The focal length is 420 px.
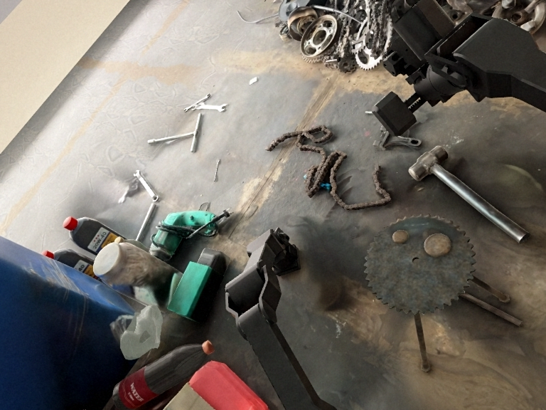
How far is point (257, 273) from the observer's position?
0.656 m

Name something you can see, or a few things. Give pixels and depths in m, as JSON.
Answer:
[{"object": "large dusty plastic jar", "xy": [143, 282], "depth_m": 1.069}, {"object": "green grey case", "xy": [190, 290], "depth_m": 1.070}, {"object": "steel hammer", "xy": [431, 162], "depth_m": 0.937}, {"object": "dished sprocket", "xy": [335, 33], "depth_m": 1.356}]

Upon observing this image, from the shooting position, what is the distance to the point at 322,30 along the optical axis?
4.818ft

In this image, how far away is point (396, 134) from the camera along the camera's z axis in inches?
25.53

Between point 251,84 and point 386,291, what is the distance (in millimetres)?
1085

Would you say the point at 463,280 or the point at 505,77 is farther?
the point at 463,280

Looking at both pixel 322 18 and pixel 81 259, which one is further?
pixel 322 18

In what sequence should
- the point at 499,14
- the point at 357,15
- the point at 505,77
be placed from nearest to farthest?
the point at 505,77
the point at 499,14
the point at 357,15

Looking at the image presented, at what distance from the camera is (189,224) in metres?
1.274

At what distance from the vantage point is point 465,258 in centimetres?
64.0

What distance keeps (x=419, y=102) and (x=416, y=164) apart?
1.074 ft

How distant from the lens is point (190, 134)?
1576mm

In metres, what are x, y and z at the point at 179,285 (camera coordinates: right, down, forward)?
(-0.246, 0.213, 1.100)

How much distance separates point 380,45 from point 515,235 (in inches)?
26.10

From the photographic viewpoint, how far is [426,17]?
0.507m

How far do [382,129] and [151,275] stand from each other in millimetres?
708

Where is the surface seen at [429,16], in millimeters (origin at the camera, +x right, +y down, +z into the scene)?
(189, -228, 507)

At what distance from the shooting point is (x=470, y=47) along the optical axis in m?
0.463
